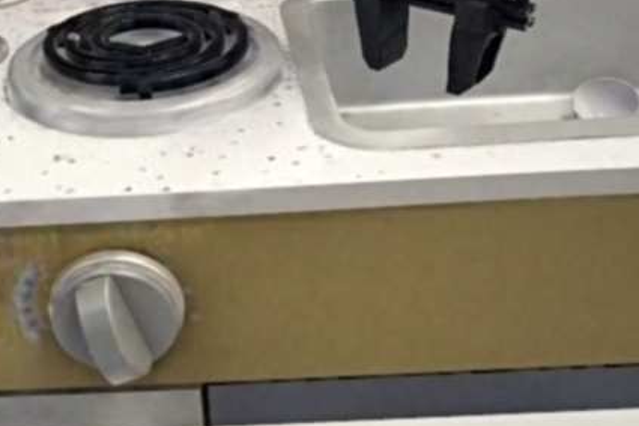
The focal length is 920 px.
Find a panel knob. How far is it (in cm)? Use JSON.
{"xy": [89, 315], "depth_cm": 34.7}
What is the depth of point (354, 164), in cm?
36.1
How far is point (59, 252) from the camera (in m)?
0.365
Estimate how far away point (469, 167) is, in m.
0.354
